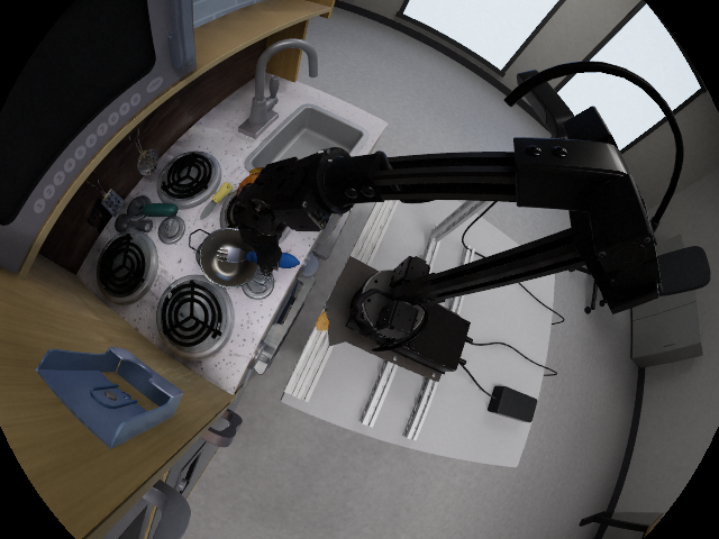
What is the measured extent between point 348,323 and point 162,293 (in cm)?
31.1

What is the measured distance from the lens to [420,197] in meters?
0.15

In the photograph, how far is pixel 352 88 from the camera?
154.2cm

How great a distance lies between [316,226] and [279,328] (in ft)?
1.32

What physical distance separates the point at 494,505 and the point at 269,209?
172.5cm

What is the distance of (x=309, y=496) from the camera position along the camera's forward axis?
30.58 inches

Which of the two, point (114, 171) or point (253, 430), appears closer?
point (114, 171)

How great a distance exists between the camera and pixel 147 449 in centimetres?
9.3

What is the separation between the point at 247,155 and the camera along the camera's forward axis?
480 mm

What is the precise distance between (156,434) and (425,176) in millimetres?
228

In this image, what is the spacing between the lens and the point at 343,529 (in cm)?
75.1

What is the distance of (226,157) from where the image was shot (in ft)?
1.52

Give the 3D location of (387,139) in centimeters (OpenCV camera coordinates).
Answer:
(16.1, -75.8, 144.9)

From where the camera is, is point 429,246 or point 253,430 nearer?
point 429,246

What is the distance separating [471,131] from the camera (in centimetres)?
177.4

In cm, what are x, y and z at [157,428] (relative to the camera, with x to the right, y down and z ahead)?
(-13.5, 10.6, 12.3)
